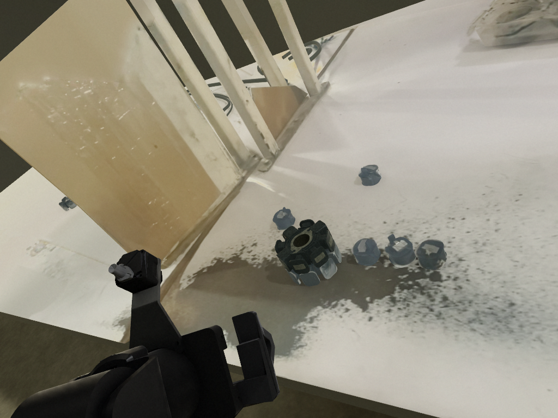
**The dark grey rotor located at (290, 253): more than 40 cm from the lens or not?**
Yes

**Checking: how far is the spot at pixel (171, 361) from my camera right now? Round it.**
29 cm

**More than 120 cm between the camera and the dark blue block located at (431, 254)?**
No

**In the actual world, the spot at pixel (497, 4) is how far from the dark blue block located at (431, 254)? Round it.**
70 cm

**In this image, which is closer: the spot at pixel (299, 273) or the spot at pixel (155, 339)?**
The spot at pixel (155, 339)

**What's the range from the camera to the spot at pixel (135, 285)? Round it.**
32 cm

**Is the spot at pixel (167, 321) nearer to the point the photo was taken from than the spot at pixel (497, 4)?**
Yes

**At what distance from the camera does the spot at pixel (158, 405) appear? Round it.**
24 cm

